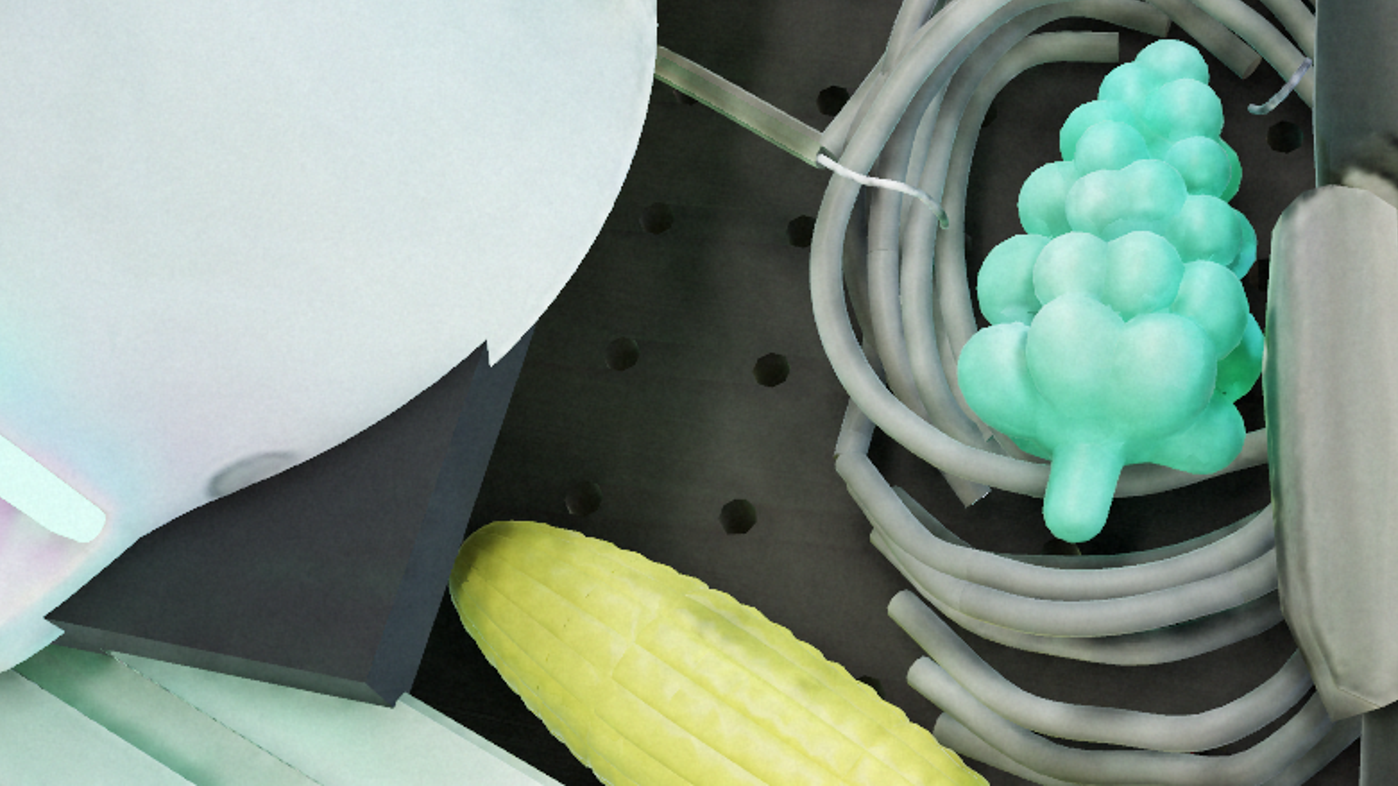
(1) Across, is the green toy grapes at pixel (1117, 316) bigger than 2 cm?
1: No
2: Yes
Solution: 2
